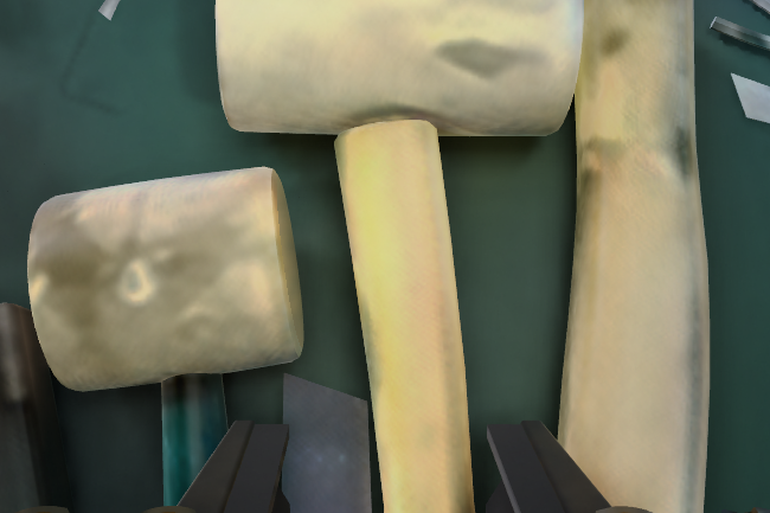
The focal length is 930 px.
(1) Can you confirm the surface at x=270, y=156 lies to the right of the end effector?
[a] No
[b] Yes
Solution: a
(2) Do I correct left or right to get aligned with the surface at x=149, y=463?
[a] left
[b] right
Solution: a
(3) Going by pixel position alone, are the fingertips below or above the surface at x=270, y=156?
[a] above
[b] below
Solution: b
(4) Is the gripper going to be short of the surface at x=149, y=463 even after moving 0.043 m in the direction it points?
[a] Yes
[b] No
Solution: b
